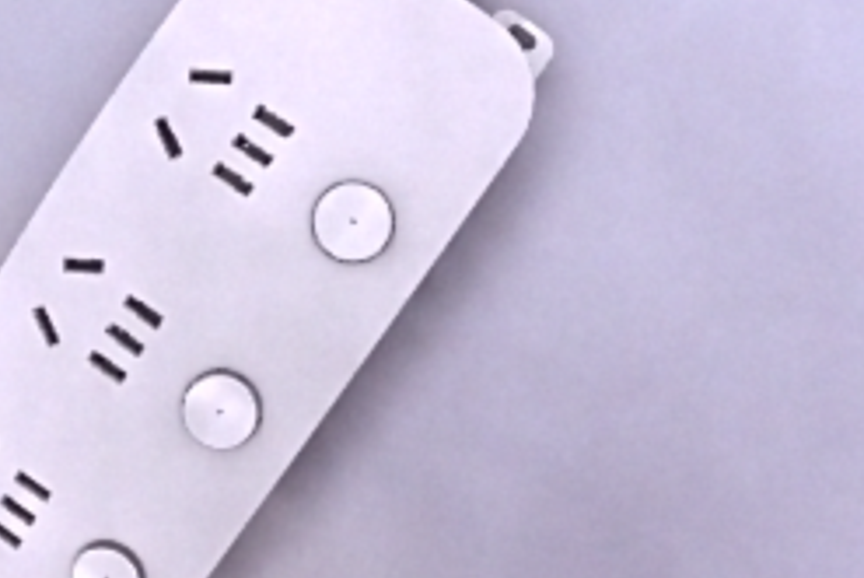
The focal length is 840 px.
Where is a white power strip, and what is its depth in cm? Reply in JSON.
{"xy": [78, 401], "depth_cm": 15.3}
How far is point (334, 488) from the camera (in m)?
0.19
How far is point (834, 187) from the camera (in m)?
0.18
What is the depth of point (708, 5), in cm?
17.5
